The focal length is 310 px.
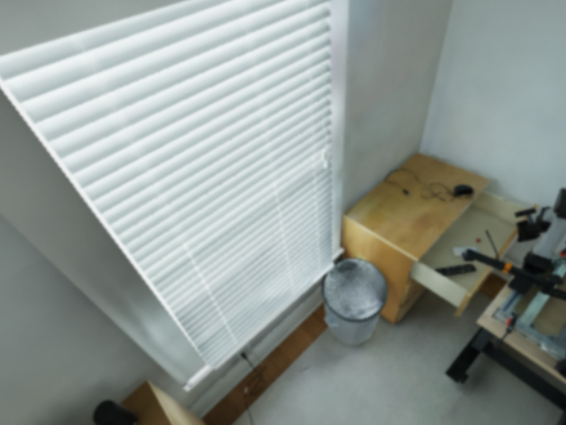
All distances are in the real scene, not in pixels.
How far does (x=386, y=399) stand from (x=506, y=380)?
70.0 centimetres

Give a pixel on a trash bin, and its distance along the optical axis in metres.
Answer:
(364,291), 1.812 metres

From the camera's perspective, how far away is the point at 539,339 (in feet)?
4.163

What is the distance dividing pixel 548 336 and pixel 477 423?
0.782 meters

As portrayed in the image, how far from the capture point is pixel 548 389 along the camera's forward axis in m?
1.684

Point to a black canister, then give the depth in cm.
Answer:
[131, 417], 115.5 cm

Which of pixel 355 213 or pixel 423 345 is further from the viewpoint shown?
pixel 423 345

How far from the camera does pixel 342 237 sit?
1999 mm

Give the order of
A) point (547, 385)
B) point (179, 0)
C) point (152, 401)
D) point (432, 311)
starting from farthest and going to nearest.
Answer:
point (432, 311)
point (547, 385)
point (152, 401)
point (179, 0)

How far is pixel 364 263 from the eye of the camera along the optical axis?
1907 mm

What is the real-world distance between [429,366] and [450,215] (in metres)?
0.944

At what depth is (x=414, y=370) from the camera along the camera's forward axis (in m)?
1.928

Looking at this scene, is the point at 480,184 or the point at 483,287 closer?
the point at 480,184

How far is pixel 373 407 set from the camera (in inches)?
71.36

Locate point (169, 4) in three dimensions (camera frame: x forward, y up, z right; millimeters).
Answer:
(629, 437, -242)

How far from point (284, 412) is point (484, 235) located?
159.0 centimetres

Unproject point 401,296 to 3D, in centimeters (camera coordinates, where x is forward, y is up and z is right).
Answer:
(187.2, -50.4, 70.4)

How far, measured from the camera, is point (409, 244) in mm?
1649

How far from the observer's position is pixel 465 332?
205.3 centimetres
